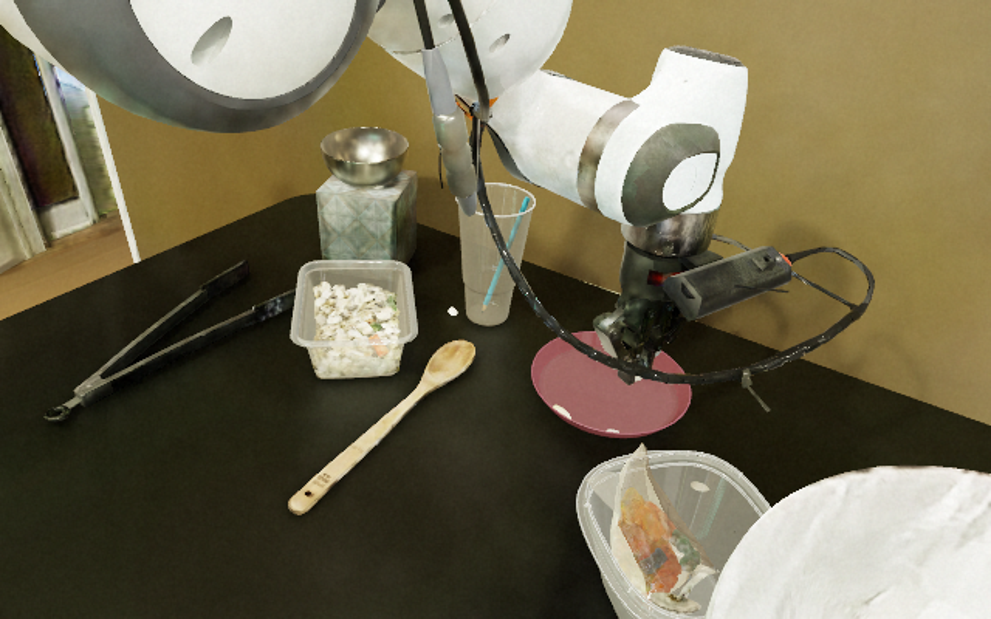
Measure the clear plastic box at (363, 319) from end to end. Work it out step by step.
Actual span ≈ 13.9 cm
Opposite edges: (293, 319), (416, 319)
Apparent span = 416 − 293 = 123 px
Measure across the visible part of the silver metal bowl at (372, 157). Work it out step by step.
Actual span ≈ 11.4 cm
Opposite edges: (322, 157), (407, 157)
Apparent span = 407 − 322 = 85 px
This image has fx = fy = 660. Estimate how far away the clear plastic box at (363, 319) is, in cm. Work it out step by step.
Depth = focal length × actual span ÷ apparent span = 660 × 13.9 ÷ 123 = 74.6 cm
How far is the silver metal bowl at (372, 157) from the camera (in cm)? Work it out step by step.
Depth = focal length × actual span ÷ apparent span = 660 × 11.4 ÷ 85 = 88.5 cm
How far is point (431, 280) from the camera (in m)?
0.964
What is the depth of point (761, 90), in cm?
74.9
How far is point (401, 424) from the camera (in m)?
0.712
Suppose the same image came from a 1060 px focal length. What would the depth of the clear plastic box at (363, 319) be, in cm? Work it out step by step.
Depth = focal length × actual span ÷ apparent span = 1060 × 13.9 ÷ 123 = 119.8 cm
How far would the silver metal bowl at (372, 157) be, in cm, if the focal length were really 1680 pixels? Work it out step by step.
Depth = focal length × actual span ÷ apparent span = 1680 × 11.4 ÷ 85 = 225.3 cm
